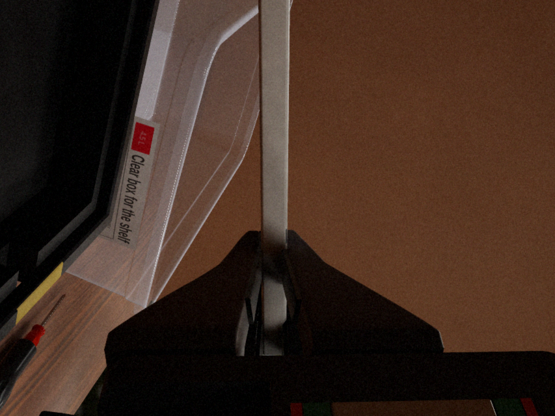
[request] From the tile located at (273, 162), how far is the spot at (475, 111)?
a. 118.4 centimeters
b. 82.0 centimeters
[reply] b
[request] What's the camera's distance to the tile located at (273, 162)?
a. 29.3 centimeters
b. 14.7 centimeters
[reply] b
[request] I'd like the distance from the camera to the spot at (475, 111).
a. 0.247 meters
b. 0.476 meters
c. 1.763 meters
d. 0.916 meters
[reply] d
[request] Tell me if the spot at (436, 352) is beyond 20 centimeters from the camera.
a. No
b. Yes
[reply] a
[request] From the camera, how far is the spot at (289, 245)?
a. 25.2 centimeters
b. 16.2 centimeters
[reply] b
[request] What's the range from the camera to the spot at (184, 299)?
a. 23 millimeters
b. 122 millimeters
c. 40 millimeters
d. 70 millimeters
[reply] b
